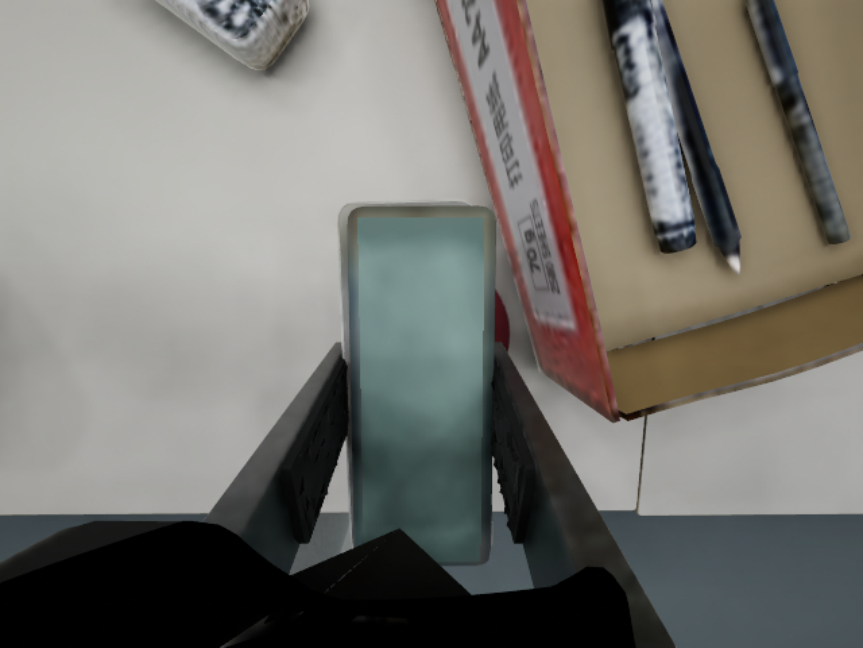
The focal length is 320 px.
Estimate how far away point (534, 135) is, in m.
0.117
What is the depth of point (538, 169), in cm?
12.1
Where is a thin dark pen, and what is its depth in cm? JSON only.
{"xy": [785, 64], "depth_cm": 15.7}
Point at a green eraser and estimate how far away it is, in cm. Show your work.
Position in the image: (422, 312)
Edges: (346, 382), (490, 382)
Span in the image = 490 − 346 = 144 px
Physical span ≈ 4.0 cm
Distance = focal length × physical span / span in the image = 320 × 4.0 / 144 = 8.9 cm
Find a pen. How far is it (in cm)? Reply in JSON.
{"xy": [673, 197], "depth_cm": 15.8}
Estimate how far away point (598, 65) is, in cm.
16.5
